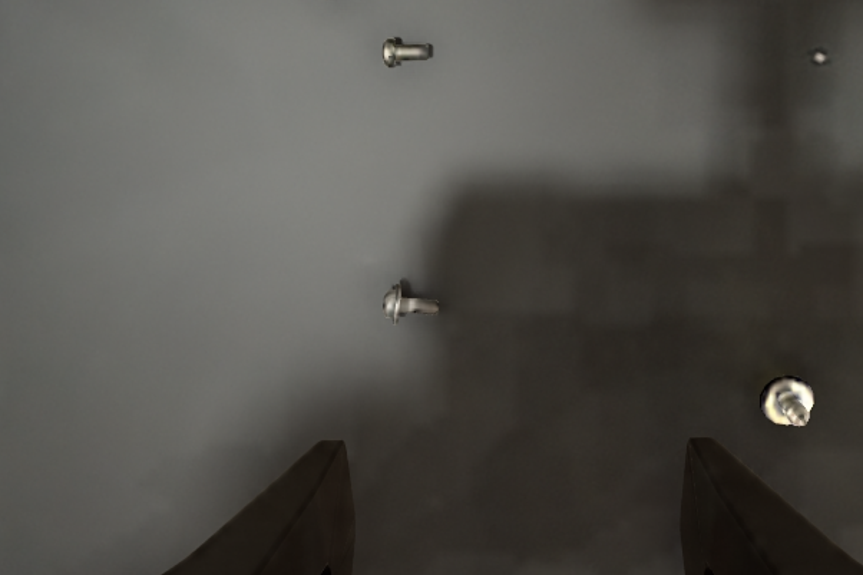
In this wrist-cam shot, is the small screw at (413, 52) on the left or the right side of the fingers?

Left.

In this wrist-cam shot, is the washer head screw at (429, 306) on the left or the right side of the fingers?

Left.

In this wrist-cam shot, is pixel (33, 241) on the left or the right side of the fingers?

Left.

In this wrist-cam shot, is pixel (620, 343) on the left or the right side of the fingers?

Right.

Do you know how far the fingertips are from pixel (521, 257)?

Roughly 3.0 in.

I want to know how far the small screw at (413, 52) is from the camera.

Roughly 6.8 in.

